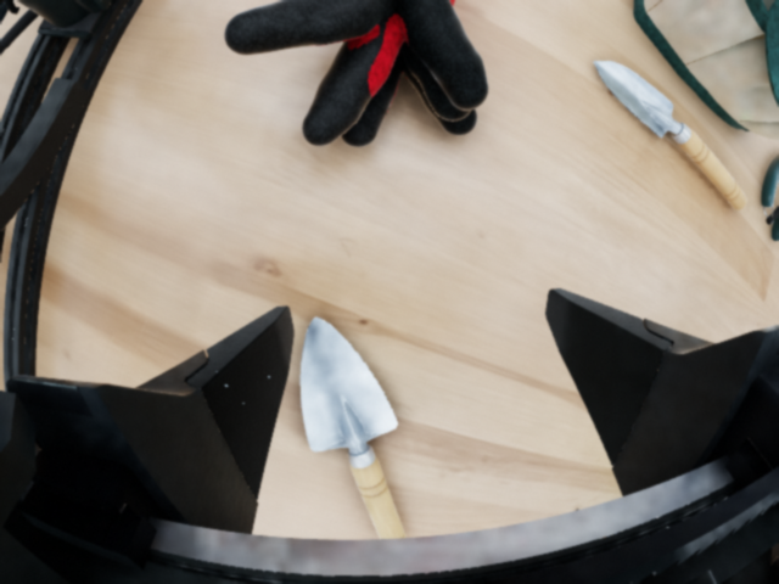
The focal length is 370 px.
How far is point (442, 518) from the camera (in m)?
0.214
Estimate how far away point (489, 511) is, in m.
0.217
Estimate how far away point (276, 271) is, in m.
0.182
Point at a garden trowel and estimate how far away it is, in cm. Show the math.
Pixel: (332, 393)
Edge pixels: (306, 433), (397, 424)
Span in the image = √((397 - 306)² + (433 - 424)²) = 91 px
Real span ≈ 4.9 cm
Distance from the camera = focal length · real span / span in the image = 370 · 4.9 / 91 = 19.9 cm
